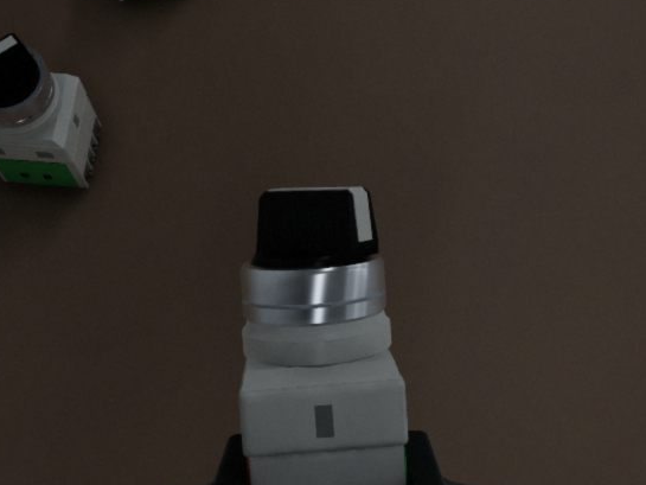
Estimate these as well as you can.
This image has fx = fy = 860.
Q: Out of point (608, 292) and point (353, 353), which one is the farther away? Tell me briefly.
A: Probably point (608, 292).
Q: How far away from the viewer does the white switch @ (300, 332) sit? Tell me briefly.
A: About 6.2 in from the camera.
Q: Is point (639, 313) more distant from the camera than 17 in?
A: No
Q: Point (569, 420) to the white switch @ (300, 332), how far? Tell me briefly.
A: Just about 7.2 in.
